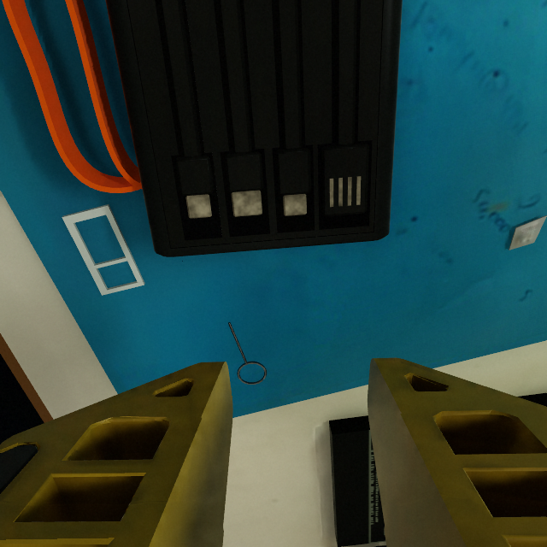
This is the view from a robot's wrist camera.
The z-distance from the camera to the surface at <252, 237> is 0.147 m.
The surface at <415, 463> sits 0.065 m from the camera.
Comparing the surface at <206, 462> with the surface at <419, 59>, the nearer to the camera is the surface at <206, 462>.
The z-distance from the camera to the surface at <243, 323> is 0.190 m.
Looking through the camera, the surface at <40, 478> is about 0.061 m away.
